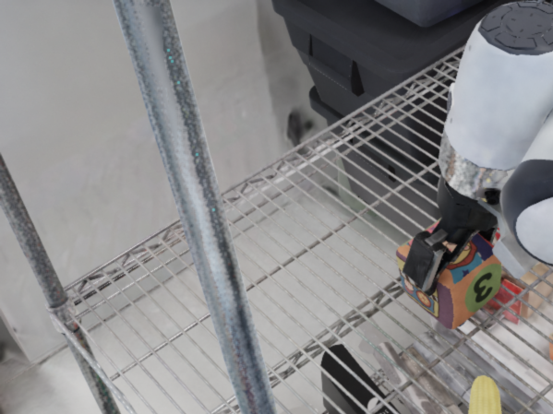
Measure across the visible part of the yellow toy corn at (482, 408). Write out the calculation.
True size ≈ 3.1 cm
Opposite edges: (468, 408), (501, 408)
Size in pixels = 501 − 468 = 33 px
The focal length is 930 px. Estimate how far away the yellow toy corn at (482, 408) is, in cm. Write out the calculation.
Distance from the camera = focal length × true size / size in pixels = 930 × 3.1 / 33 = 87.4 cm
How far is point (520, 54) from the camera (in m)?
0.707
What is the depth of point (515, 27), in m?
0.722
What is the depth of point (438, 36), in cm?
163.6
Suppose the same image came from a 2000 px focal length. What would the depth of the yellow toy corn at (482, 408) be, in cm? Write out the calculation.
Distance from the camera = focal length × true size / size in pixels = 2000 × 3.1 / 33 = 187.9 cm
